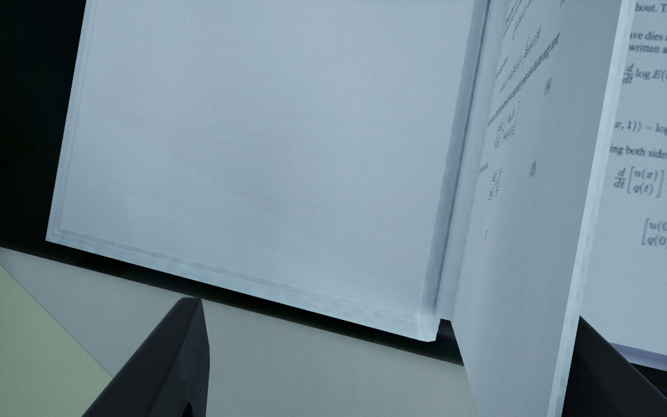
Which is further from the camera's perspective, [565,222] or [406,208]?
[406,208]

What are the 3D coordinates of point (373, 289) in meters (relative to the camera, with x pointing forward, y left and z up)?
(0.265, -0.014, -0.029)

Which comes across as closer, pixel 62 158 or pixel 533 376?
pixel 533 376

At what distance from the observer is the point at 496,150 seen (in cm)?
19.9

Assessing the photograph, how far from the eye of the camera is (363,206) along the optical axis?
0.269 metres

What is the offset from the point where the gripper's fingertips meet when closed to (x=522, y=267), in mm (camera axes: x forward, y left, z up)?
(3, -24, 8)

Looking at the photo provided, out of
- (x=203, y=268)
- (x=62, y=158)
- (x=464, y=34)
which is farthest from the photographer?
(x=62, y=158)

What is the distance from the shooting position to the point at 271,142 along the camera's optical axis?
0.954 ft

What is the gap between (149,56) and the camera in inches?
12.80

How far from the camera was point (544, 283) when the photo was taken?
96 mm

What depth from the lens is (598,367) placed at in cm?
9.0

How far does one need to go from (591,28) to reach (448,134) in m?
0.160

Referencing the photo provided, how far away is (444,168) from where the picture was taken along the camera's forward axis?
255 millimetres

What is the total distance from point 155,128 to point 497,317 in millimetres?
219

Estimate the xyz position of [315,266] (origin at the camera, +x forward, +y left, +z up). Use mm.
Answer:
(277, 7, -22)

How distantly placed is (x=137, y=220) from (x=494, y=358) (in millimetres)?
222

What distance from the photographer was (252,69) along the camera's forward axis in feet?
0.977

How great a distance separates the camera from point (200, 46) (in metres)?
0.312

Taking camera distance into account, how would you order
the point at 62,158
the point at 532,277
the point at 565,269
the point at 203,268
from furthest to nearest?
the point at 62,158 > the point at 203,268 > the point at 532,277 > the point at 565,269

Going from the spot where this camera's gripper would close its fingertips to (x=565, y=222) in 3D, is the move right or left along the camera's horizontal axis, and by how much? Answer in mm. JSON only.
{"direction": "right", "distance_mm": 22}

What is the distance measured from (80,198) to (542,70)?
256mm

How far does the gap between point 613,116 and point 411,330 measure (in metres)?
0.185

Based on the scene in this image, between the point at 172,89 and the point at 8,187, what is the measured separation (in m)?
0.118

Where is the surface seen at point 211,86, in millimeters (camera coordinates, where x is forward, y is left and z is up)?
(307, 50, 50)

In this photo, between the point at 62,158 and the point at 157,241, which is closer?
the point at 157,241

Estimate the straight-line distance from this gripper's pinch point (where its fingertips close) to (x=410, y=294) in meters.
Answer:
0.145

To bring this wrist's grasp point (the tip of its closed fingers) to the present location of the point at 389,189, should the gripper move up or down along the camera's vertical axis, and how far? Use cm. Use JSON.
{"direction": "up", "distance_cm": 2.5}
